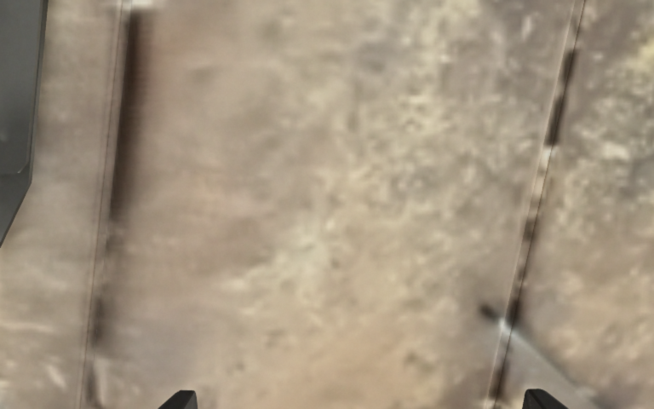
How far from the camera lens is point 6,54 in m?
0.193

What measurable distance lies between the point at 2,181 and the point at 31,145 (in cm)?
1.6

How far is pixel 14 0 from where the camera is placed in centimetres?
19.1

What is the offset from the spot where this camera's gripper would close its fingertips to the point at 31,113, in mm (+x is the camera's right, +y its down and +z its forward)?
(-99, -67, 86)

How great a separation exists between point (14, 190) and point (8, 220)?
10mm

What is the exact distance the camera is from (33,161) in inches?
7.98

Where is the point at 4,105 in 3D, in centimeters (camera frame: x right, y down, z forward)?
(-10.2, -3.1, 19.6)

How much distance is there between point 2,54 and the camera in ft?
0.635

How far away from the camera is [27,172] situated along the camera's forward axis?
201 mm

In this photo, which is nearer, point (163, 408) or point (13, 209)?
point (163, 408)

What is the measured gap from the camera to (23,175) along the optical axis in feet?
0.660

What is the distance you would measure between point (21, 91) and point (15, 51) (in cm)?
1.2

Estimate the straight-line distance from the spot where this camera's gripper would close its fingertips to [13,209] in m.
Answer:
0.147

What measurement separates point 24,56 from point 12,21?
11 mm

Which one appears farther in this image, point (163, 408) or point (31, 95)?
point (31, 95)

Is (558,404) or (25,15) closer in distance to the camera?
(558,404)

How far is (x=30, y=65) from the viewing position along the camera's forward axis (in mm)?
194

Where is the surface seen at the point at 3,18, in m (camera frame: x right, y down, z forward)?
(-0.100, -0.057, 0.192)

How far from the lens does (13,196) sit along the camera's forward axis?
203mm

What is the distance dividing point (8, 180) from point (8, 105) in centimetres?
2.4

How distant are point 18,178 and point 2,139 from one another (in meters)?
0.013

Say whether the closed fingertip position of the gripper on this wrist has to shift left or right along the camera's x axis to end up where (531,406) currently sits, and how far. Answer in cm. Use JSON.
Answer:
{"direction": "right", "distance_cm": 2.8}

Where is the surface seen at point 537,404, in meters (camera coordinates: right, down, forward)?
(0.034, 0.032, 0.100)

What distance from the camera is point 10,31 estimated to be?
19.2 cm
